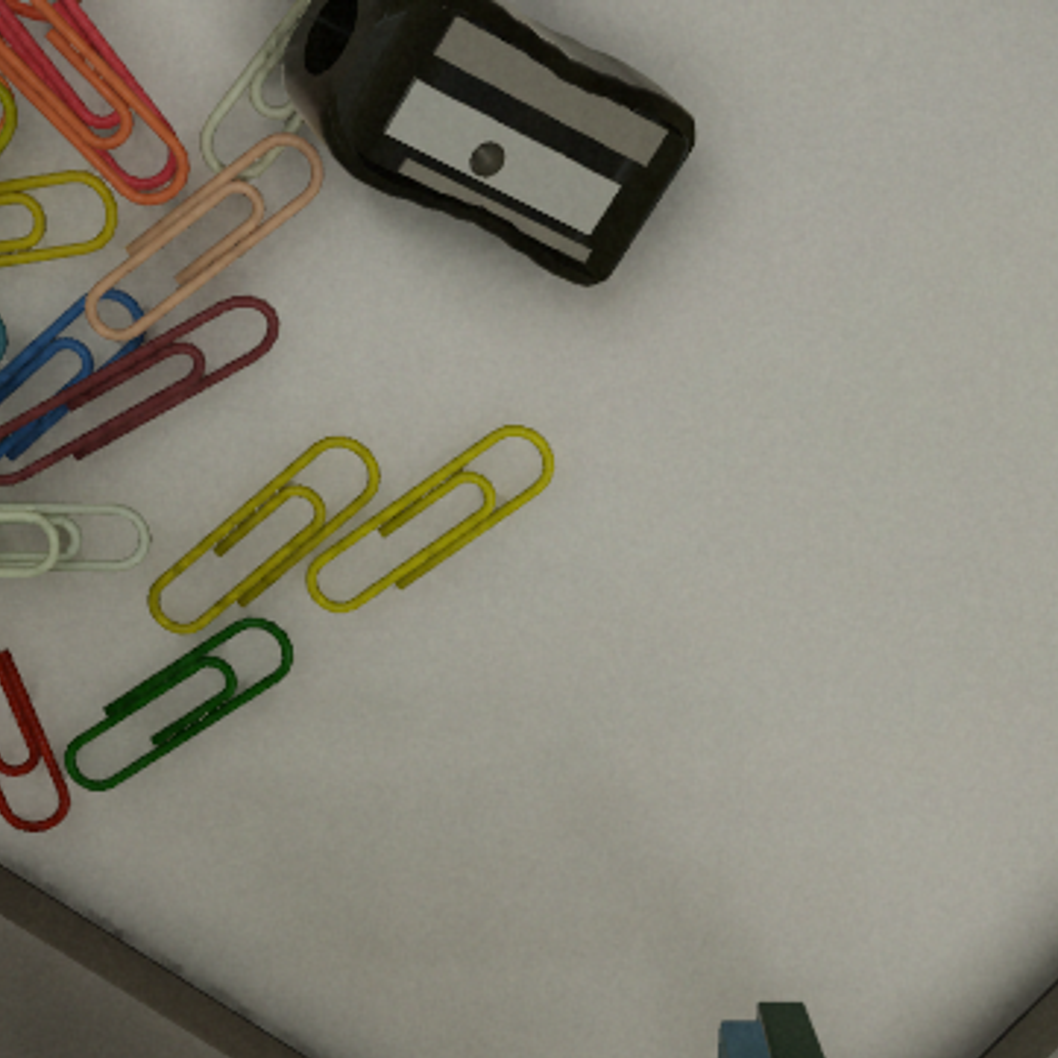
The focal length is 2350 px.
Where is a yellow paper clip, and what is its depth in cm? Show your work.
Position in the image: (455, 543)
Edge pixels: (318, 603), (547, 439)
Apparent size = √((547 − 318)² + (603 − 439)²) = 282 px
Actual size ≈ 2.9 cm
Depth = focal length × actual size / apparent size = 2350 × 2.9 / 282 = 24.2 cm
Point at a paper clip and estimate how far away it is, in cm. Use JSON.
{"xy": [98, 438], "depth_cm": 23.5}
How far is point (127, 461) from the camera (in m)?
0.238
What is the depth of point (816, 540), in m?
0.241
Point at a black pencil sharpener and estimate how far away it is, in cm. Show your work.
Position in the image: (514, 109)
Edge pixels: (299, 23), (656, 202)
Apparent size = √((656 − 299)² + (202 − 23)²) = 399 px
Actual size ≈ 3.7 cm
Depth = focal length × actual size / apparent size = 2350 × 3.7 / 399 = 21.8 cm
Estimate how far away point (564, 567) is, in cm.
24.2
